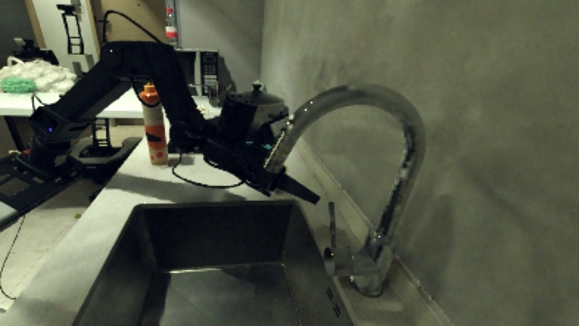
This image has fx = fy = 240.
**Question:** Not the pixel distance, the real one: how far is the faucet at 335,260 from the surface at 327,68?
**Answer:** 52.6 centimetres

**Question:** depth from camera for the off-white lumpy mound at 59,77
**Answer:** 131.6 centimetres

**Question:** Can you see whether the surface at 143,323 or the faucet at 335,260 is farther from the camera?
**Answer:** The surface at 143,323

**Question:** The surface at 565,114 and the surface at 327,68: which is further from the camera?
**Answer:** The surface at 327,68

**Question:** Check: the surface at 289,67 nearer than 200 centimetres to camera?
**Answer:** Yes

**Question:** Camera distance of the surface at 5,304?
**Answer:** 97.0 centimetres

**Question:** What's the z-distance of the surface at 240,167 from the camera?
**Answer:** 39.2 centimetres

